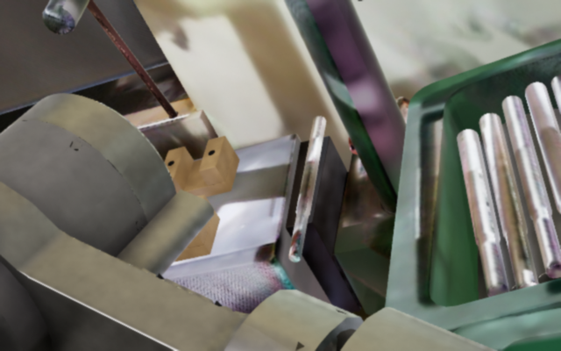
The camera is separated from the long silver rod at (314, 146) by 0.693 m.
In the comparison between pixel (118, 154) and pixel (223, 311), the closer to the camera is pixel (223, 311).
In the real scene, pixel (223, 311) and the long silver rod at (314, 146) are separated by 0.429 m, point to point.
Between pixel (118, 154) and pixel (191, 57), the distance is 0.425 m.
The distance from pixel (268, 205) to pixel (515, 271) is 0.217 m.
The distance between the camera and pixel (191, 57) comes out to 0.730 m.
The camera sees pixel (515, 271) at a depth of 0.489 m.
